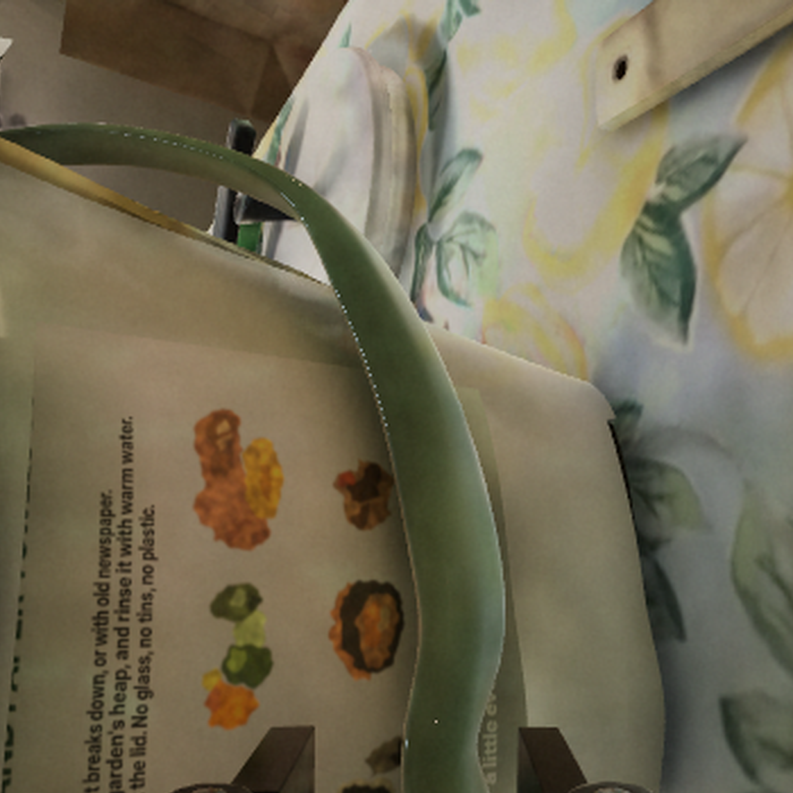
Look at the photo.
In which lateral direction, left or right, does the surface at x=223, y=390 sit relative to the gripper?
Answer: Left.
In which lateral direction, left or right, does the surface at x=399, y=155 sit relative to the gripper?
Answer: Left.
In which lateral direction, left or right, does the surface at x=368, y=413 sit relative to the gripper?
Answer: Left.
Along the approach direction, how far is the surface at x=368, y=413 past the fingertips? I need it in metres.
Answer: 0.066 metres.
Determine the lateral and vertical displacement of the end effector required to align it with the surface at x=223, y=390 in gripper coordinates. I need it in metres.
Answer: 0.043 metres to the left, 0.069 metres up.
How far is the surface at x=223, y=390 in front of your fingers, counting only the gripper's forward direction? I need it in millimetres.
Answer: 48 millimetres.
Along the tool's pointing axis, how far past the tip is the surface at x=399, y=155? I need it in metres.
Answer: 0.249 metres.
